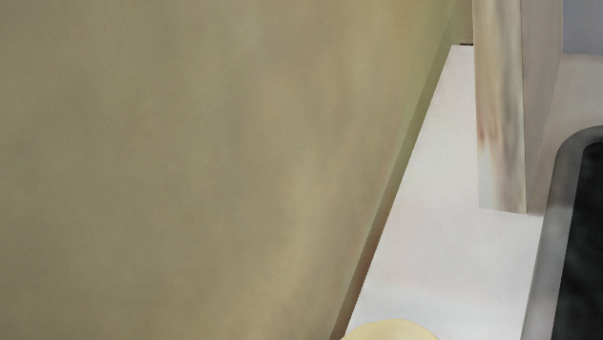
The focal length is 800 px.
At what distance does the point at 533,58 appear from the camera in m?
0.212

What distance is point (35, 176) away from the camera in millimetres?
104

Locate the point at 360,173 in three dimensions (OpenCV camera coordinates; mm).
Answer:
(16, 1, 224)

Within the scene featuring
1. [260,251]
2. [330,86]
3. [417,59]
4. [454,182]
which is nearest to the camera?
[260,251]

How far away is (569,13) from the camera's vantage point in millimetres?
264

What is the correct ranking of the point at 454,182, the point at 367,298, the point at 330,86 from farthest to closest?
the point at 454,182 > the point at 367,298 > the point at 330,86

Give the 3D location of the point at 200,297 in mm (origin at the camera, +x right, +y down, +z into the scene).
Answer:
(-18, 23, 146)

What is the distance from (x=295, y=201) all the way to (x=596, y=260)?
0.274 feet

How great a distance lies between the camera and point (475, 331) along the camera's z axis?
20.4 cm

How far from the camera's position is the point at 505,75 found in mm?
196

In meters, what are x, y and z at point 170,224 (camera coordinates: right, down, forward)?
(-0.022, 0.009, 0.135)

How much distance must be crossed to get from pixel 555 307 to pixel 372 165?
0.215ft

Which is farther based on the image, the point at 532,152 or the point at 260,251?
the point at 532,152

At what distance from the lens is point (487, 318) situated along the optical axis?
206 millimetres

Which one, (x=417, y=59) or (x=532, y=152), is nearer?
(x=532, y=152)

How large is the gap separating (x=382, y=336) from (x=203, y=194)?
62 mm

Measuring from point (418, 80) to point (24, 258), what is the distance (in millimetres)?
189

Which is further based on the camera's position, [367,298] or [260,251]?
[367,298]

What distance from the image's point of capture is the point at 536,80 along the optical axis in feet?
0.724

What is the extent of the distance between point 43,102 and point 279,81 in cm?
7.2

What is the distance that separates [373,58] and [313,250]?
61mm

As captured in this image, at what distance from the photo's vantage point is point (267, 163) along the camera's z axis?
0.550ft

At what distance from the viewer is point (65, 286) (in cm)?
11.1
